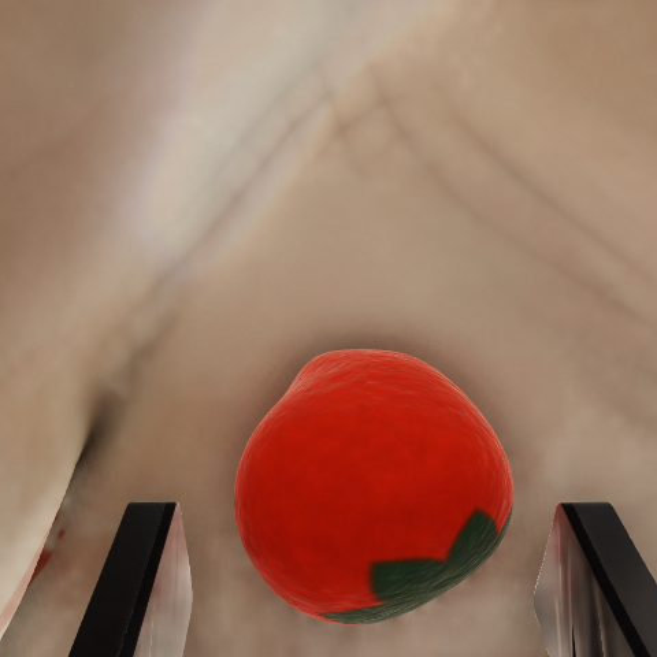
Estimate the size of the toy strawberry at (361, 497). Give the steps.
Real size ≈ 3.8 cm
Endpoints: (271, 588), (465, 394)
Size in the image = √((465 − 271)² + (588 − 394)²) = 274 px
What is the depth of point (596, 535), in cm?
7.5
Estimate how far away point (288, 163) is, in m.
0.111
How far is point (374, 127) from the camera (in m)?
0.108
